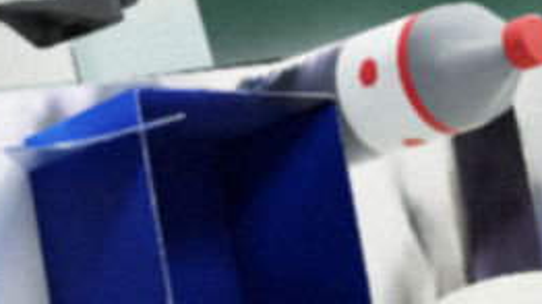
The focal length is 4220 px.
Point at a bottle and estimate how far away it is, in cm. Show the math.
Location: (464, 56)
Edge pixels: (381, 27), (422, 144)
Size in pixels = sqrt((422 - 381)**2 + (144 - 27)**2) = 124 px
Real size ~ 6.8 cm
Distance = focal length * real size / size in pixels = 4220 * 6.8 / 124 = 231.4 cm
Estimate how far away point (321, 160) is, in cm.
230.2
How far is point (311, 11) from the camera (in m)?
3.121
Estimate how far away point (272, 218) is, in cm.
232.0
